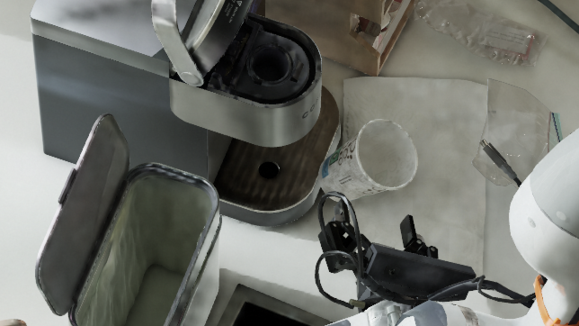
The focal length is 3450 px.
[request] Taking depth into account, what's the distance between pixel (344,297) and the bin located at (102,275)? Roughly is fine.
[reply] approximately 0.3 m
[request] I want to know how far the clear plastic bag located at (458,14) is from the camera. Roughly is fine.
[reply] approximately 4.4 m
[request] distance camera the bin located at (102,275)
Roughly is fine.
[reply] approximately 4.0 m
